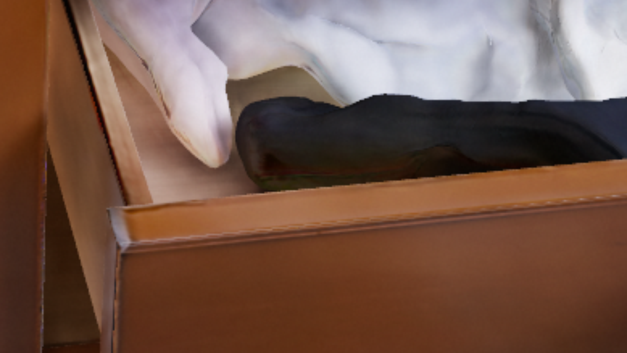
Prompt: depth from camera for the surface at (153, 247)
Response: about 63.7cm

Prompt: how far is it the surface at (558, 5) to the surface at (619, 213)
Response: about 15.9cm

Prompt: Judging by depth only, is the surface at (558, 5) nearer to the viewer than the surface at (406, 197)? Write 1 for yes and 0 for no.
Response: 0

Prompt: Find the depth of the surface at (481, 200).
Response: about 66.4cm

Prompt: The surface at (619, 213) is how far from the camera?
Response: about 67.7cm

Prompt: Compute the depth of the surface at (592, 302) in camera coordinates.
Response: about 69.8cm

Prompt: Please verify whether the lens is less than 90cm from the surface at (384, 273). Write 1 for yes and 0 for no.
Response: 1

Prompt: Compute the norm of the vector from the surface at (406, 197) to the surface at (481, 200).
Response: about 2.2cm

